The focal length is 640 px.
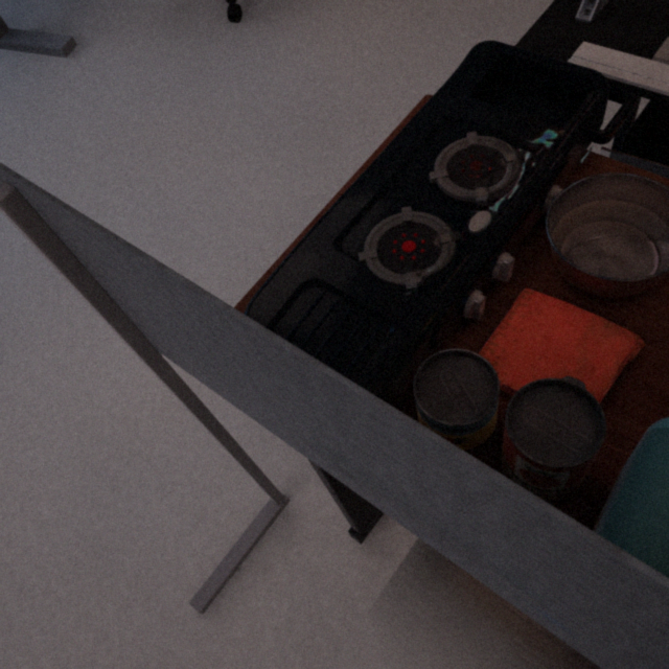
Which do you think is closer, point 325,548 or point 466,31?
point 325,548

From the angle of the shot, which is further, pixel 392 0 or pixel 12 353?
pixel 392 0

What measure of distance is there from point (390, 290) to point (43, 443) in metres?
1.164

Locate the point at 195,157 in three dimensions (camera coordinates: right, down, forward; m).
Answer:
(-0.395, -0.506, 1.829)

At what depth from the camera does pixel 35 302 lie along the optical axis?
1.661 meters

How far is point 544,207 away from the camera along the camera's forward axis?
23.66 inches

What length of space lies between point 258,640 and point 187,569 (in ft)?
0.646

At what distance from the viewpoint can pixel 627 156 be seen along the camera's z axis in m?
0.634

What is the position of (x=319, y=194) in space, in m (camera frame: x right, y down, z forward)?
(-0.039, -0.364, 1.670)

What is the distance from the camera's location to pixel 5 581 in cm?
129.5

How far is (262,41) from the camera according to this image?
6.715 feet

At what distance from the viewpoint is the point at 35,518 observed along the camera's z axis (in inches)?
53.25

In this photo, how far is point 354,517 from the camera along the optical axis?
1.085m

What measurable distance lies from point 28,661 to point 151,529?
1.032ft

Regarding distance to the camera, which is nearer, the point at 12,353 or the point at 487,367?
the point at 487,367

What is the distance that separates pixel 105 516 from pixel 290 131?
3.691 ft

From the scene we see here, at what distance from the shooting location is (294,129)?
181.3cm
